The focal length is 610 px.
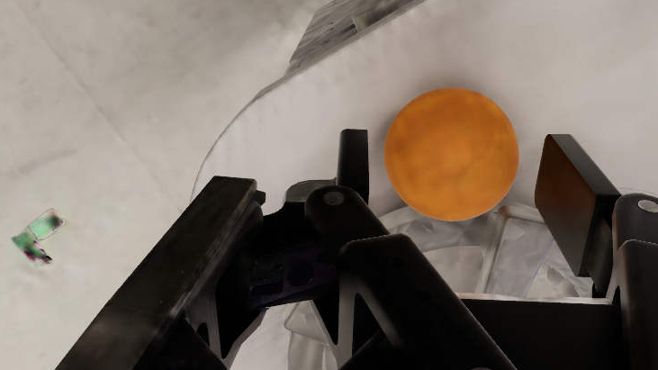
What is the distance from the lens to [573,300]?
103 mm

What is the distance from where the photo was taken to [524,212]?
0.637 feet

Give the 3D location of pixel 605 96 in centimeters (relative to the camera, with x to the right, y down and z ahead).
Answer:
(9.1, -2.9, 20.2)

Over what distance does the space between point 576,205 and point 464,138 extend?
3.8cm

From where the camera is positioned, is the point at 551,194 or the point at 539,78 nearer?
the point at 551,194

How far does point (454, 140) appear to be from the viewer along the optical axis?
171mm

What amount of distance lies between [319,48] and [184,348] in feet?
0.73

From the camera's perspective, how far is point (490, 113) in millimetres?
176

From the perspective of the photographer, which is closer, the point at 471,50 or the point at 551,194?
the point at 551,194

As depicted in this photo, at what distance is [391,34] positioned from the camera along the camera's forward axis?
0.20m

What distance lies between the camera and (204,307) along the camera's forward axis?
0.10 meters

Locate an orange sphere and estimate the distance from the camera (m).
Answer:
[447, 134], 0.171 m

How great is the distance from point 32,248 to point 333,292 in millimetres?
703

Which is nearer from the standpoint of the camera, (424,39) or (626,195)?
(626,195)

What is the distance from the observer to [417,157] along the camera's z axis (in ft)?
0.57

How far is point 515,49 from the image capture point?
197mm

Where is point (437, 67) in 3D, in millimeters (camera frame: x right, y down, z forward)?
(35, -39, 200)

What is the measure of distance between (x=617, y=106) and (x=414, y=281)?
143 millimetres
